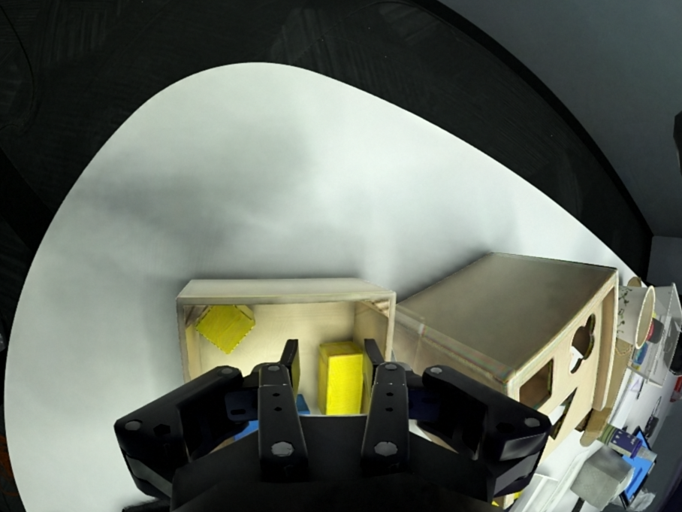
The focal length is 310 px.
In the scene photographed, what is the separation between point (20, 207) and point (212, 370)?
118.1 centimetres

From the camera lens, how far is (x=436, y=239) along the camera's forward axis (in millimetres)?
271

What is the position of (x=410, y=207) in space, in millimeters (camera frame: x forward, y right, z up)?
(260, 60, 41)

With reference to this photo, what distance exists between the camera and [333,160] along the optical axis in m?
0.234

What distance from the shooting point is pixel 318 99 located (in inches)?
8.89

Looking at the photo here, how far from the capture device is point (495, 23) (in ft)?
3.268

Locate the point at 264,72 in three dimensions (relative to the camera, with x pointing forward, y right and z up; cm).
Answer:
(21.0, -5.9, 14.5)

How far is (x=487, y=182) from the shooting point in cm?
28.7

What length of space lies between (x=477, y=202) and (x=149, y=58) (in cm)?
108.8

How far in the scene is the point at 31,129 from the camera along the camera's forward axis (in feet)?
2.029

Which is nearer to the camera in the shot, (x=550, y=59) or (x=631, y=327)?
(x=631, y=327)

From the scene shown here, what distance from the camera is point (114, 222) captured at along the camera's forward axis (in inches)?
7.24

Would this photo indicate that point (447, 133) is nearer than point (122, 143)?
No

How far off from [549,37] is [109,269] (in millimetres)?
1655

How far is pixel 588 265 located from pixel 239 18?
1.196m

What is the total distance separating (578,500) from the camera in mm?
597

